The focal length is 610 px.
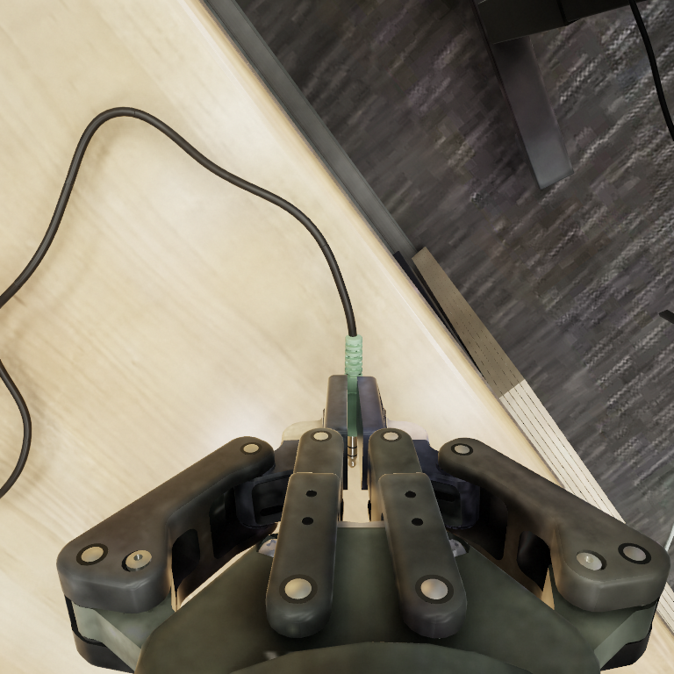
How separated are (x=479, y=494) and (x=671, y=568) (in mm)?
1683

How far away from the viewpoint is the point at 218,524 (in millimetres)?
164

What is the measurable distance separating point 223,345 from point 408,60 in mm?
999

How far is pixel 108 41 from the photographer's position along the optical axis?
190mm

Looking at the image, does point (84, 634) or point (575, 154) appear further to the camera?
point (575, 154)

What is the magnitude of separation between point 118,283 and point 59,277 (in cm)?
2.0

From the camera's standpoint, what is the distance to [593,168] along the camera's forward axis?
116.8cm

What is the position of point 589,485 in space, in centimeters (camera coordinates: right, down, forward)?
(29.0, 17.1, 70.6)

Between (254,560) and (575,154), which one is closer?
(254,560)

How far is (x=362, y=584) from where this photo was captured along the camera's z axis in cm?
12.2

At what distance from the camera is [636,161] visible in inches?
45.90

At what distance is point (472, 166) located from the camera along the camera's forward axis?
115.6 centimetres

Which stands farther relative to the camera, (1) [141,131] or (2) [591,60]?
(2) [591,60]

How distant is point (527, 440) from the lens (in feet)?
0.845

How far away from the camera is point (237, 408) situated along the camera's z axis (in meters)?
0.239

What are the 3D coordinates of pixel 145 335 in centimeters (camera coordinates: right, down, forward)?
(-7.1, 0.0, 22.6)

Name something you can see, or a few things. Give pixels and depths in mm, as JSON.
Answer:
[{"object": "black cable", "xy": [233, 178], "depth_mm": 187}]
